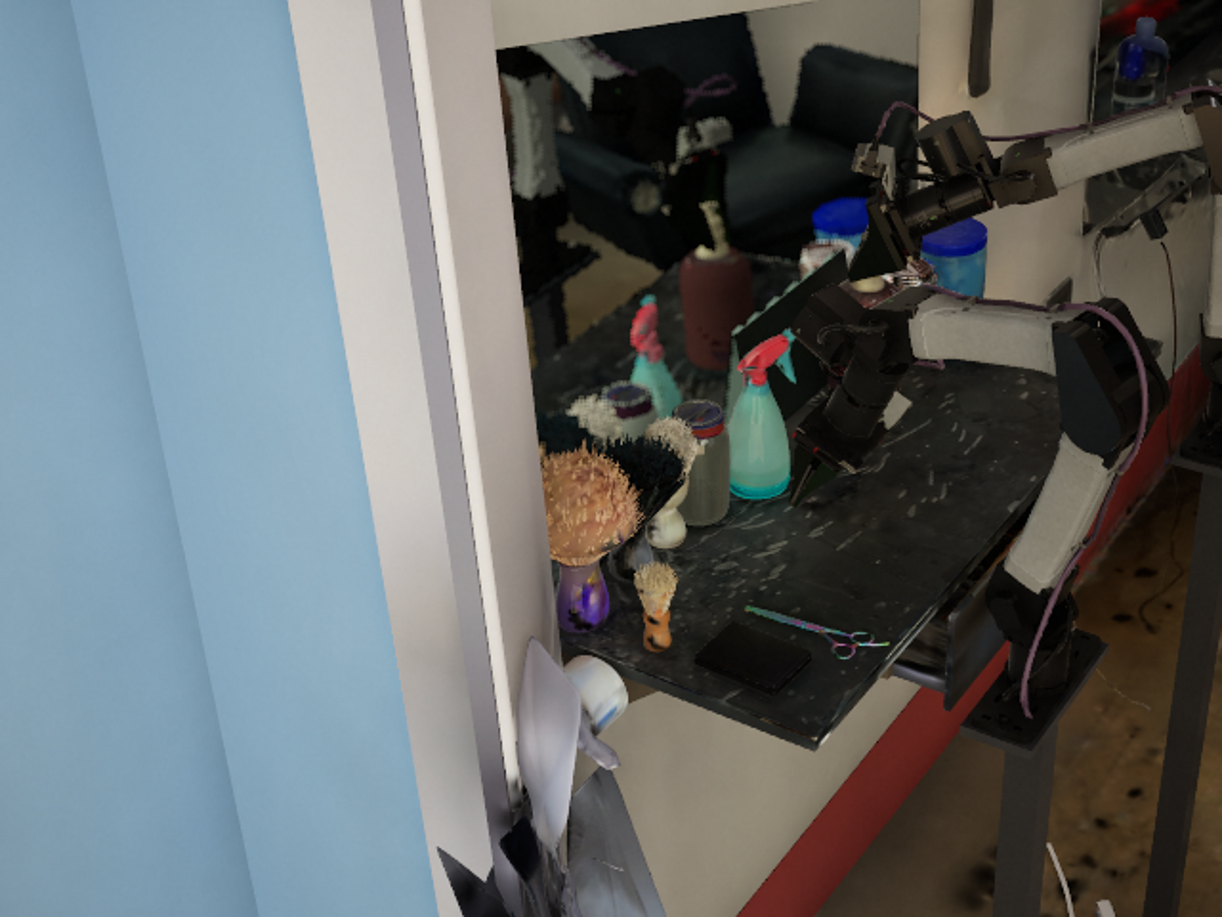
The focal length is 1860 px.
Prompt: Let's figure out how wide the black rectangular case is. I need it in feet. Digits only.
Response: 0.4

